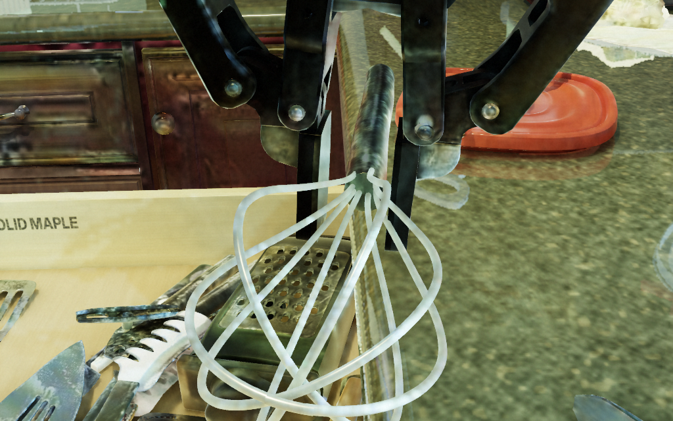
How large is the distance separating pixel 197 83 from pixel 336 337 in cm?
54.6

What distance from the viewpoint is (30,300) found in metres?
0.689

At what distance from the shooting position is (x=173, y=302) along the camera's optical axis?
0.643m

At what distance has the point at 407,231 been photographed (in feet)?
0.794

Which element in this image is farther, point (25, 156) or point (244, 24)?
point (25, 156)

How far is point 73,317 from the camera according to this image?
2.178 feet

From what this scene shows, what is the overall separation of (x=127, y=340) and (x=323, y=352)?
154mm

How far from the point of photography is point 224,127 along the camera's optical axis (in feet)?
3.437

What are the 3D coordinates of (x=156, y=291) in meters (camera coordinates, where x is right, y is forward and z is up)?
(-0.159, 0.698, -0.071)

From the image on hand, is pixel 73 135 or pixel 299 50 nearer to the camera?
pixel 299 50

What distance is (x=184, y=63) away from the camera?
1.004 metres

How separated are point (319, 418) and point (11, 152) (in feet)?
2.348

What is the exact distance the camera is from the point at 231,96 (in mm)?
227

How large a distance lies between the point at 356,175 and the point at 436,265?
0.103 meters

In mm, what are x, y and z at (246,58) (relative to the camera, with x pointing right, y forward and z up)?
(-26, 231, 44)

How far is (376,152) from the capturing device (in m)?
0.291

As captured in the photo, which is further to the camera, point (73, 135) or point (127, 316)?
point (73, 135)
